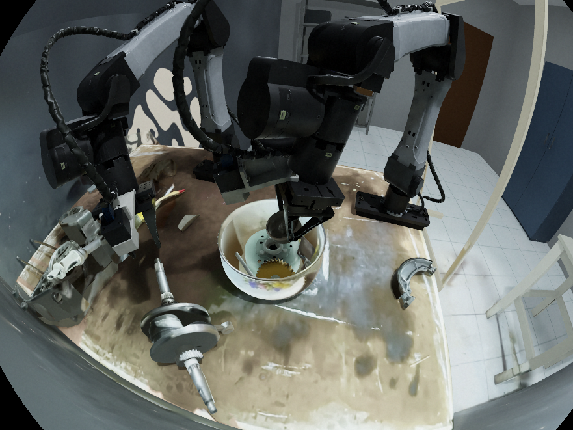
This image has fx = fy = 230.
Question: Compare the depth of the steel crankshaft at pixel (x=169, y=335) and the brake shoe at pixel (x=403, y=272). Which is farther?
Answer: The brake shoe

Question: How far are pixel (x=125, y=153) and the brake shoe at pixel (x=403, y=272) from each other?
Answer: Approximately 51 cm

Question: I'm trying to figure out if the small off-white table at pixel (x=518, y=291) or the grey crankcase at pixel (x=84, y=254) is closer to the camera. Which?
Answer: The grey crankcase

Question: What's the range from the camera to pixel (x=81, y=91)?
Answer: Approximately 19 cm

